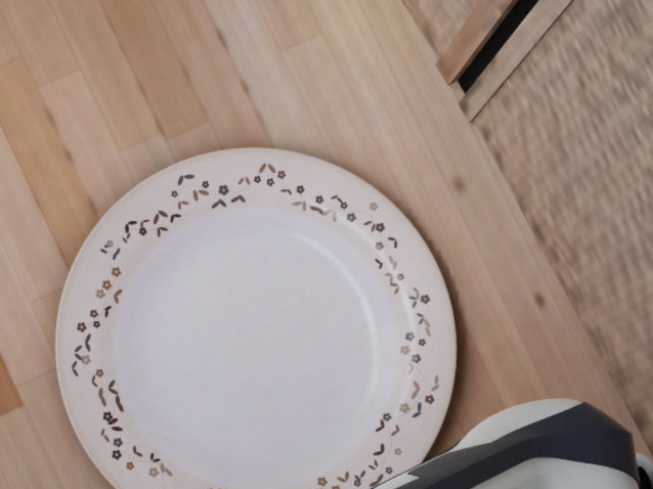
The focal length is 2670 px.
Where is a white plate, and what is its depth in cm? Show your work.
Pixel: (254, 401)
Endpoints: (87, 454), (417, 230)
Apparent span = √((417 - 87)² + (454 - 230)²) = 399 px
True span ≈ 27.1 cm
Distance from the camera = focal length · true span / apparent span = 2670 · 27.1 / 399 = 181.3 cm
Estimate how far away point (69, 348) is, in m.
1.780
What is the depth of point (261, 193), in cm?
181.4
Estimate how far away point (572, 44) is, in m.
1.562
